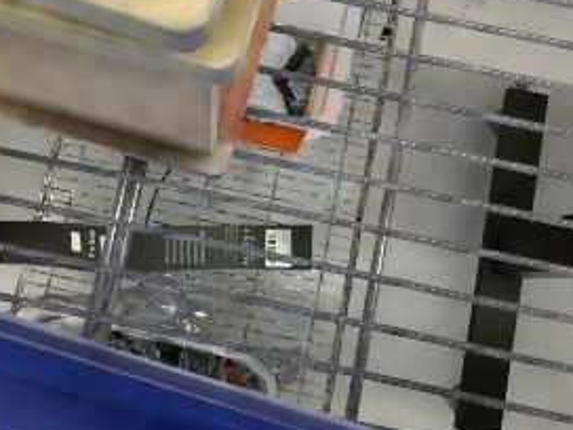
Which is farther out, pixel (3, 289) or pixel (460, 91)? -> pixel (460, 91)
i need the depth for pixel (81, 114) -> 17.9 centimetres
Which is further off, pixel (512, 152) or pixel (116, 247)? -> pixel (512, 152)
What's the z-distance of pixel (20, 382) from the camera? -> 5.7 centimetres
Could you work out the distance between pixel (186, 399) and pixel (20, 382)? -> 2.2 centimetres
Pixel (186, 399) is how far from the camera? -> 6.1 centimetres
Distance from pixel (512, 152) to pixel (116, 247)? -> 88.1 centimetres
